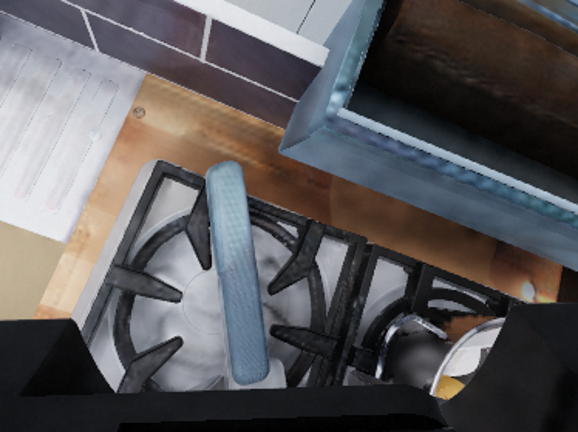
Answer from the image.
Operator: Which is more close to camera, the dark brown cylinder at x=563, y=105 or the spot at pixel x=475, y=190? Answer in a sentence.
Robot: Of the two, the dark brown cylinder at x=563, y=105 and the spot at pixel x=475, y=190, the one nearest the camera is the spot at pixel x=475, y=190.
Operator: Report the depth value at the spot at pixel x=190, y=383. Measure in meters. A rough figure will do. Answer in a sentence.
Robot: In this image, the depth of the spot at pixel x=190, y=383 is roughly 0.25 meters.
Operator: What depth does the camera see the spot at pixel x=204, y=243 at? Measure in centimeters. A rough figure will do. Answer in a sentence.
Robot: Measured from the camera, the spot at pixel x=204, y=243 is 23 centimeters away.
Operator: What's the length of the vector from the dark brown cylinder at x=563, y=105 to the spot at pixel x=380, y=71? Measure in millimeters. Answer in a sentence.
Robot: From the dark brown cylinder at x=563, y=105 to the spot at pixel x=380, y=71 it is 68 millimeters.
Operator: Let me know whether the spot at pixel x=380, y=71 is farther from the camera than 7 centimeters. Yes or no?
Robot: Yes
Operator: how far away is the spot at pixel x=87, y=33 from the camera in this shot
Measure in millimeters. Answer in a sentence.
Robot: The estimated depth of the spot at pixel x=87, y=33 from the camera is 233 millimeters.
